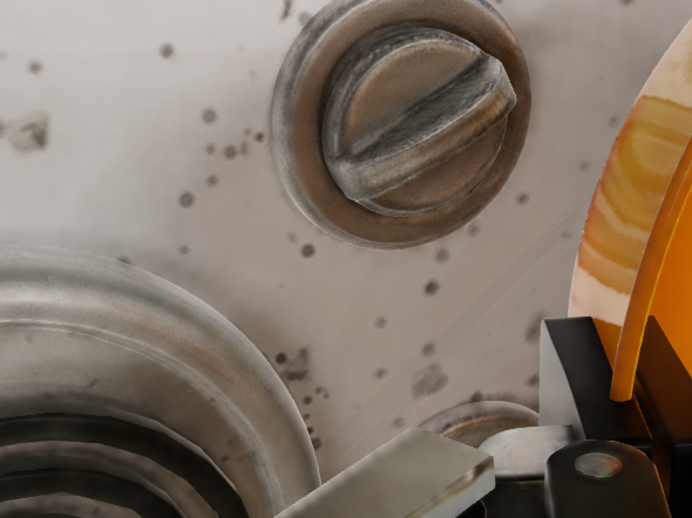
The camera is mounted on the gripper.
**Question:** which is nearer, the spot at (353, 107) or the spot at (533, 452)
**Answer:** The spot at (533, 452)

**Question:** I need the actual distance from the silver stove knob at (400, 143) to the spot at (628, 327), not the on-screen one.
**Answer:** Approx. 96 mm

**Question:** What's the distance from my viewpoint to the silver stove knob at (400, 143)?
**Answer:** Approx. 227 mm

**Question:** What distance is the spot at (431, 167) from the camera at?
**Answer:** Approx. 229 mm

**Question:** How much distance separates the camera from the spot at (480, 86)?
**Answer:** Approx. 230 mm

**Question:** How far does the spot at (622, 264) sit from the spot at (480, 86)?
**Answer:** Approx. 86 mm

